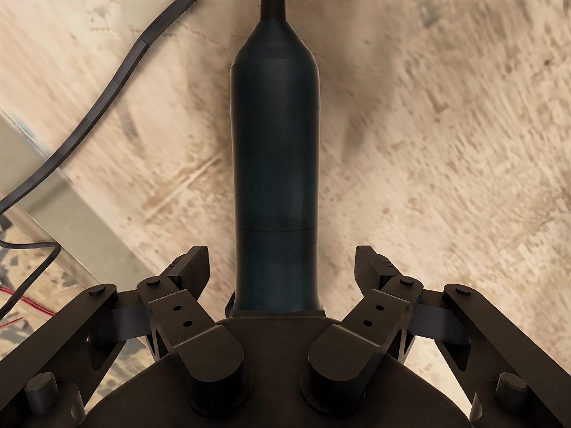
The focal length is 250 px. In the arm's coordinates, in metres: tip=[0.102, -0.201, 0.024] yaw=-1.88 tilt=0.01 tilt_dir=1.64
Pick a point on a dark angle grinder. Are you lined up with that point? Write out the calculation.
Dark angle grinder: pixel (262, 101)
Going straight down, the gripper lands at: (282, 254)
Error right in the picture ≈ -0.012 m
Error up in the picture ≈ 0.089 m
Picture right, in the arm's axes = (cos(yaw), sin(yaw)) = (cos(-1.88), sin(-1.88)) = (-0.304, -0.953)
Picture up, in the arm's axes = (-sin(yaw), cos(yaw)) = (0.953, -0.304)
Move = error right × picture right + error up × picture up = -0.012 × (-0.304, -0.953) + 0.089 × (0.953, -0.304) = (0.088, -0.016) m
New position = tip + move = (0.102, -0.201) + (0.088, -0.016) = (0.190, -0.217) m
Distance to move = √(0.088² + (-0.016)²) = 0.089 m
Lined up (within 0.02 m)? 0.089 ≥ 0.02, so no
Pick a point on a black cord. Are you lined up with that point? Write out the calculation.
Black cord: pixel (140, 48)
Going straight down, the gripper lands at: (282, 254)
Error right in the picture ≈ -0.099 m
Error up in the picture ≈ 0.129 m
Picture right, in the arm's axes = (cos(yaw), sin(yaw)) = (cos(-1.88), sin(-1.88)) = (-0.304, -0.953)
Picture up, in the arm's axes = (-sin(yaw), cos(yaw)) = (0.953, -0.304)
Move = error right × picture right + error up × picture up = -0.099 × (-0.304, -0.953) + 0.129 × (0.953, -0.304) = (0.153, 0.055) m
New position = tip + move = (0.102, -0.201) + (0.153, 0.055) = (0.255, -0.146) m
Distance to move = √(0.153² + 0.055²) = 0.163 m
Lined up (within 0.02 m)? 0.163 ≥ 0.02, so no
